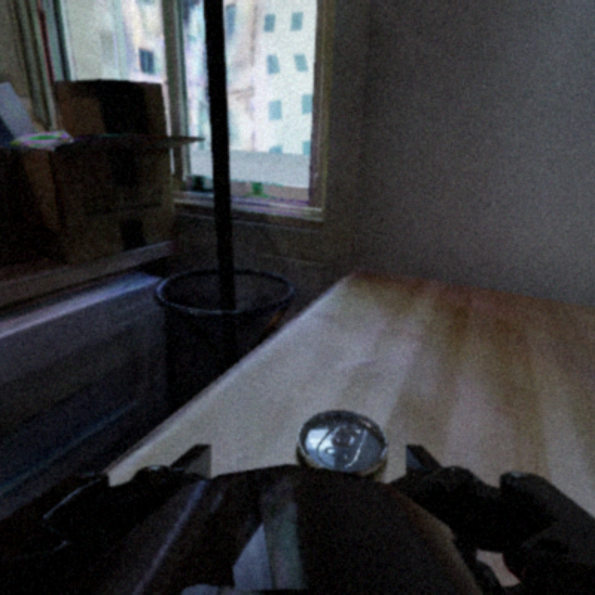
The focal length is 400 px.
Find the gripper displacement, left-right and up-down in the camera view, that aligns it with point (x=513, y=466). (in millimetres)
=> right: 202 millimetres, then down: 72 millimetres
How far ahead, along the approach direction, is point (x=507, y=467) from the gripper fingers? (in millimetres)
=> 226 millimetres
Work out how far the gripper fingertips are from point (x=384, y=449). (in millimetres)
=> 56 millimetres
Is point (x=507, y=467) left or right of the robot hand?
=> right
In the gripper frame, what's the up/down move from the current aim to point (x=507, y=467)? (in millimetres)
=> down: 73 millimetres
how far ahead of the gripper tips is point (x=513, y=466) along its axis
(in millimetres)
=> 228 millimetres
